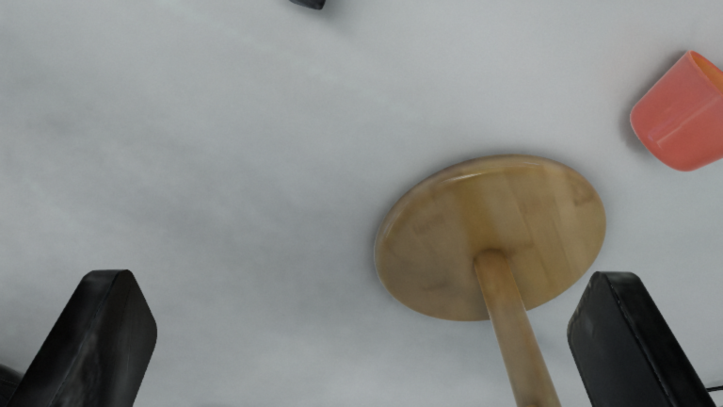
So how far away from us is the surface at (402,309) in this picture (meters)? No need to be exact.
0.39 m
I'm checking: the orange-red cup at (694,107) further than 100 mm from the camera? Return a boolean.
true
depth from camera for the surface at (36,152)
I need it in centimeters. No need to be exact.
27 cm
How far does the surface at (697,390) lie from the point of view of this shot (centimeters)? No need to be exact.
6 cm
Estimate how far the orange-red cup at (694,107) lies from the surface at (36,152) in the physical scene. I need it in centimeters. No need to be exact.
36 cm
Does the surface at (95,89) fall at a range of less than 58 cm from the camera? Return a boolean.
true
